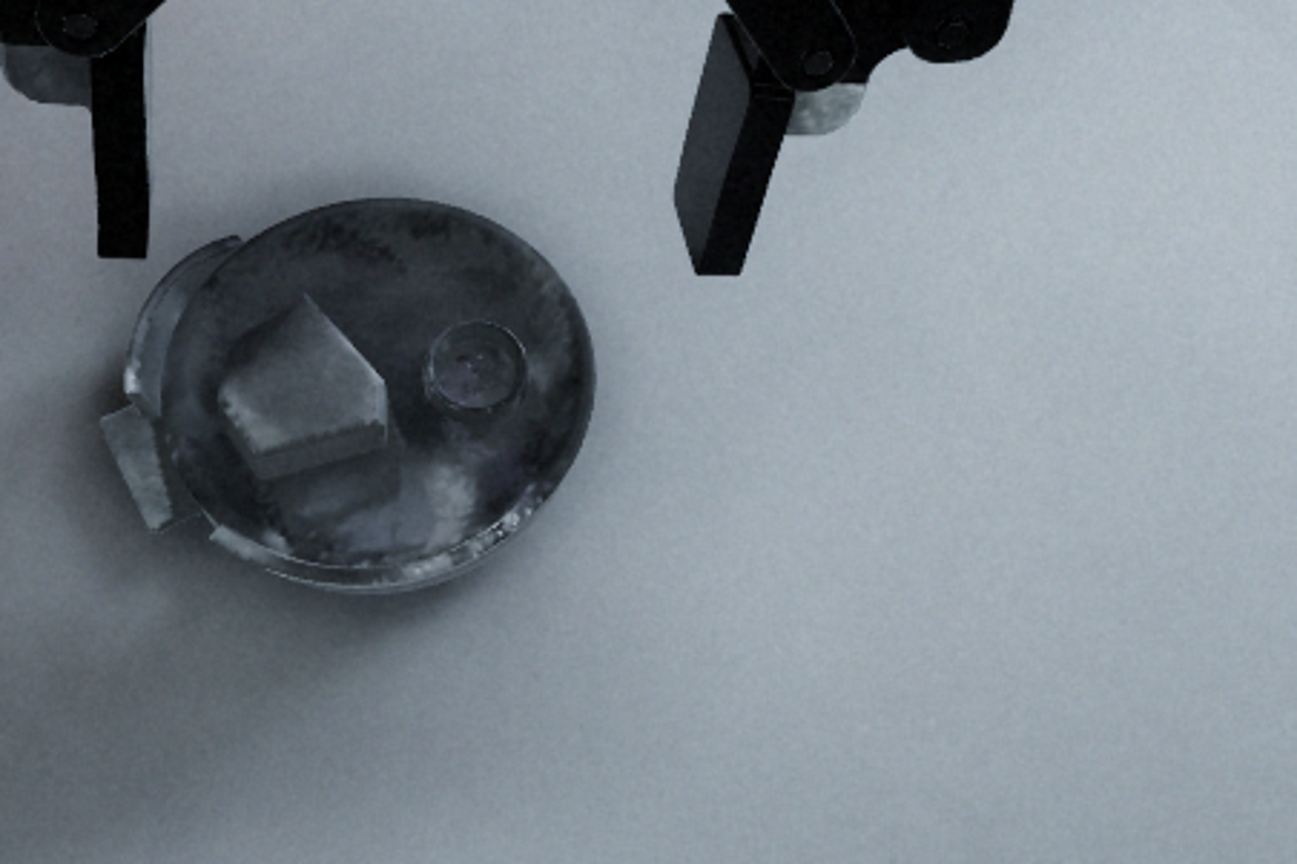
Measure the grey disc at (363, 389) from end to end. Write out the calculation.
Real size ≈ 8.7 cm
Edges: (138, 313), (573, 461)
Size in pixels = sqrt((573 - 138)^2 + (461 - 313)^2) = 459 px
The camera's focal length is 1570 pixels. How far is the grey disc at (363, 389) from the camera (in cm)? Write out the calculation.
Distance = focal length * real size / size in pixels = 1570 * 8.7 / 459 = 29.8 cm
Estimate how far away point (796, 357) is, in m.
0.32
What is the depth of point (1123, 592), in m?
0.30
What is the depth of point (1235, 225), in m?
0.34
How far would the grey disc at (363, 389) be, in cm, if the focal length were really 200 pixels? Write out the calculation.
Distance = focal length * real size / size in pixels = 200 * 8.7 / 459 = 3.8 cm
